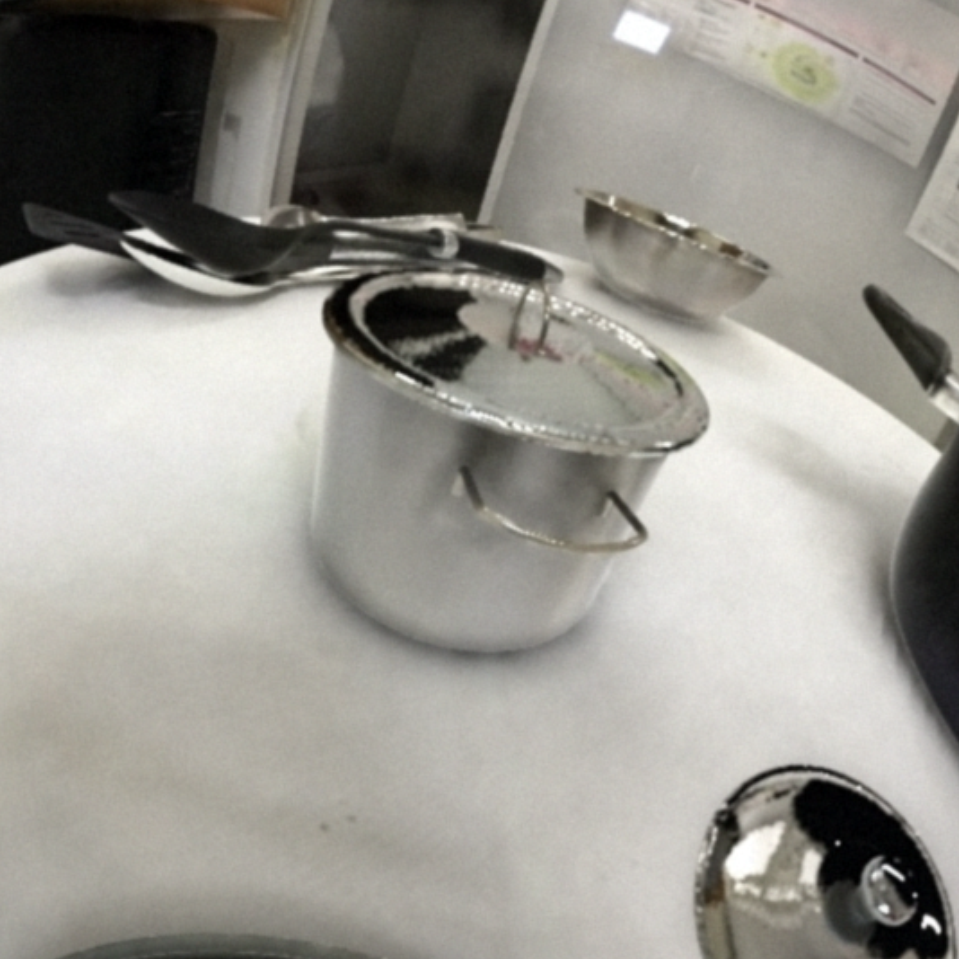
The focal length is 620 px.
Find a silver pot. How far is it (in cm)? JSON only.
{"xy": [462, 546], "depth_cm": 13.2}
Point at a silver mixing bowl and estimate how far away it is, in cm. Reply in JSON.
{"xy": [703, 279], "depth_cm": 42.8}
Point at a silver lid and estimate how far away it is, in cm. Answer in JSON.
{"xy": [582, 397], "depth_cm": 12.8}
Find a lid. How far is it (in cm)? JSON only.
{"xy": [818, 889], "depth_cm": 11.8}
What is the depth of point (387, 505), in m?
0.131
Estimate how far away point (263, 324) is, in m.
0.268
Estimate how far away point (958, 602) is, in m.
0.181
